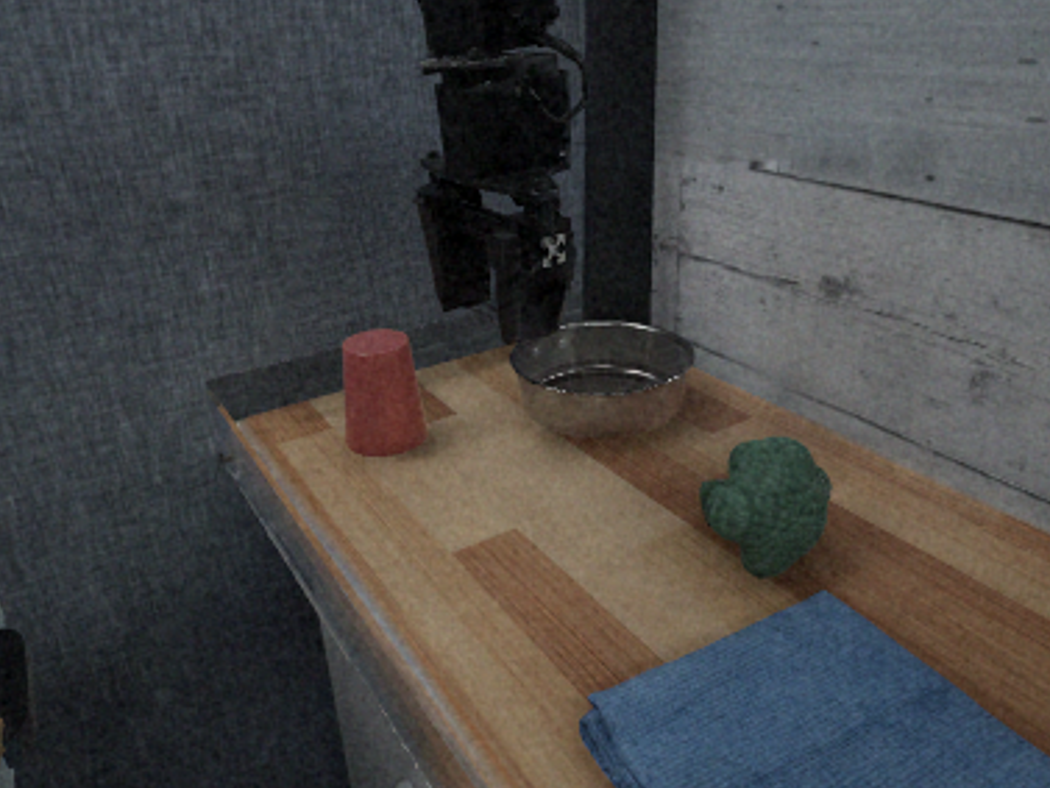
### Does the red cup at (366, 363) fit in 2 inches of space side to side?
yes

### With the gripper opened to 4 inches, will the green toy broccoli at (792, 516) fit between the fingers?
yes

